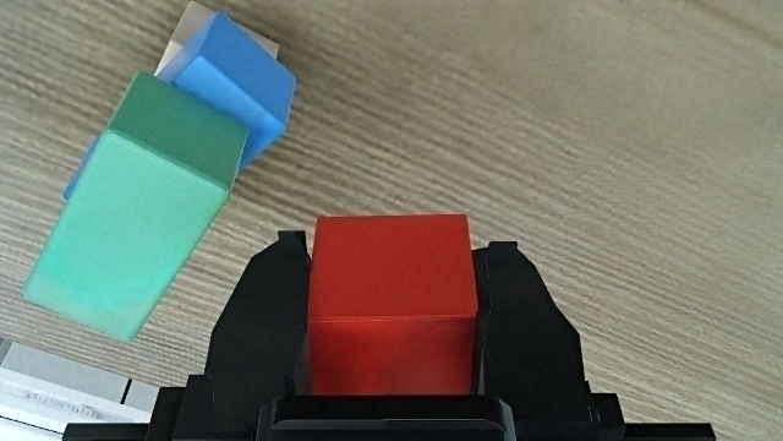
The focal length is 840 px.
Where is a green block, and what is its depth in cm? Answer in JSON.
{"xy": [92, 281], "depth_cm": 20.1}
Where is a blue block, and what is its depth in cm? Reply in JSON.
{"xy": [233, 86], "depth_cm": 20.4}
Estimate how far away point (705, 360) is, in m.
0.339
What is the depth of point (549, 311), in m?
0.138
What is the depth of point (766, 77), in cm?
26.5
